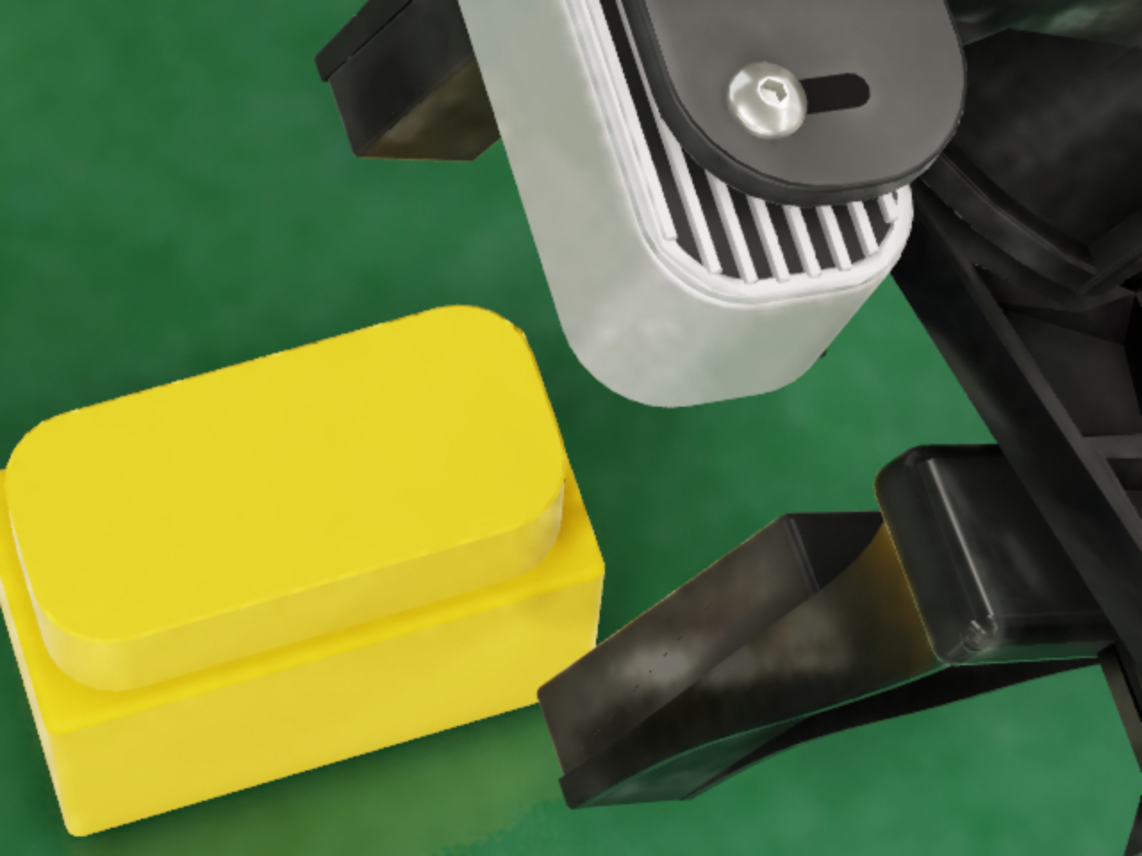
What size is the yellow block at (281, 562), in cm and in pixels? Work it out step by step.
Physical span: about 6.4 cm
Edges: (12, 642), (574, 477)
Span in pixels = sqrt((574 - 12)^2 + (642 - 477)^2) = 586 px
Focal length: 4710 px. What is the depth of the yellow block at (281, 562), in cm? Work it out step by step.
Depth = focal length * physical span / span in pixels = 4710 * 6.4 / 586 = 51.4 cm
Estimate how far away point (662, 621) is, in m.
0.483
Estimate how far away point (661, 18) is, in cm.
36.8
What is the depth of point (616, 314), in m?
0.374
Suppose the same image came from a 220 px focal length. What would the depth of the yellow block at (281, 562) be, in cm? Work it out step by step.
Depth = focal length * physical span / span in pixels = 220 * 6.4 / 586 = 2.4 cm
